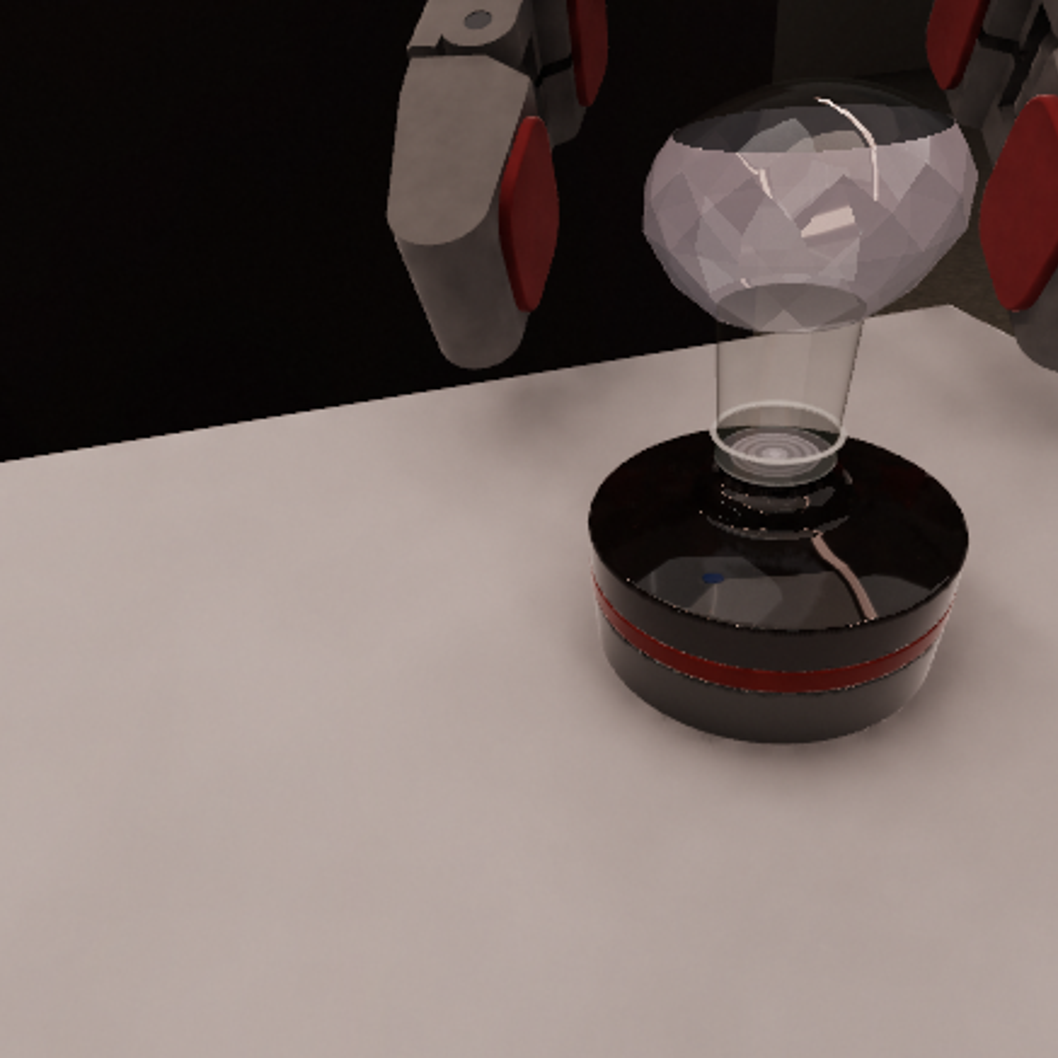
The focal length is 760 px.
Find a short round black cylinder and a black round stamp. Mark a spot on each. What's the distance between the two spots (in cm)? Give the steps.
Short round black cylinder: at (742, 720), depth ~ 10.1 cm
Black round stamp: at (795, 584), depth ~ 9.4 cm
Offset across the image ~ 1.9 cm
Depth offset = 10.1 - 9.4 = 0.7 cm
Straight-line distance = sqrt(offset across the image**2 + depth offset**2) = sqrt(1.9**2 + 0.7**2) = 2.0 cm
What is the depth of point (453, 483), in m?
0.167
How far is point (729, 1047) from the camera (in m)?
0.076
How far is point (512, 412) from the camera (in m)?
0.192
